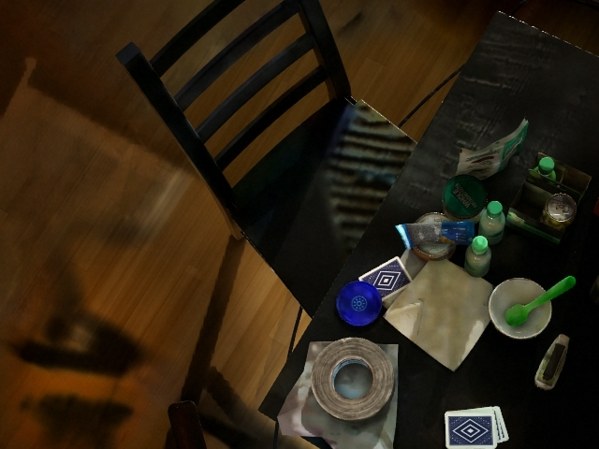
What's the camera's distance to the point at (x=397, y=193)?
roughly 2.16 meters
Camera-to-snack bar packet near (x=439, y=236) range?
roughly 2.05 meters
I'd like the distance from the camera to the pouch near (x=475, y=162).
roughly 2.02 meters
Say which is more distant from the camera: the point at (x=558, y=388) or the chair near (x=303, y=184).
the chair near (x=303, y=184)
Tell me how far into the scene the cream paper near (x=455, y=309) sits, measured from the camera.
roughly 2.07 meters
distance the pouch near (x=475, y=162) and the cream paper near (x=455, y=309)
roughly 0.28 meters
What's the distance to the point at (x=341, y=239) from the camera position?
roughly 2.45 meters
